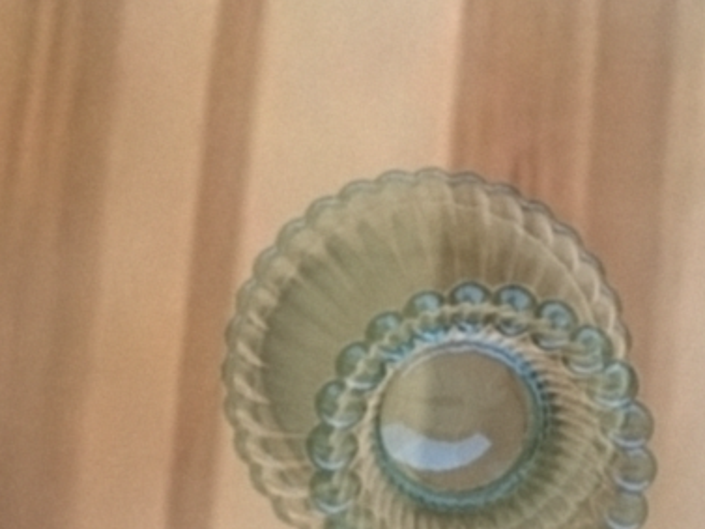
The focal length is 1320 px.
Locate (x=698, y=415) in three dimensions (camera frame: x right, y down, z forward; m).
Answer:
(0.061, 0.026, 0.232)

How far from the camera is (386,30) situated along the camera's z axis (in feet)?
0.754

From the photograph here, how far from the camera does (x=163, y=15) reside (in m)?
0.229

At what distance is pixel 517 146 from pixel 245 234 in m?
0.050

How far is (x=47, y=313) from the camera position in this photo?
0.230 m

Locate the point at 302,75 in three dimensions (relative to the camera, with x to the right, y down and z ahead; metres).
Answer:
(-0.009, -0.033, 0.230)

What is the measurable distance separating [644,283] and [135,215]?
0.090m

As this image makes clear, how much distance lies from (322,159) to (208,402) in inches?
1.84

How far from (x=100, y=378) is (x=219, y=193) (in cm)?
3.8

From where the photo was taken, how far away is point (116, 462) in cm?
23.1

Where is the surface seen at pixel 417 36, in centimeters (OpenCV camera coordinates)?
(1.1, -4.0, 23.0)

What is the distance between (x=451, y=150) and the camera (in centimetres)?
23.0

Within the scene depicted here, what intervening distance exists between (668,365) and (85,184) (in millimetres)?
107

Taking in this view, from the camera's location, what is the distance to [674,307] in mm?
231

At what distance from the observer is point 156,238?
0.230 meters

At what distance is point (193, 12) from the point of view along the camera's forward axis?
22.9 cm

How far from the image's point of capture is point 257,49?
0.753 feet
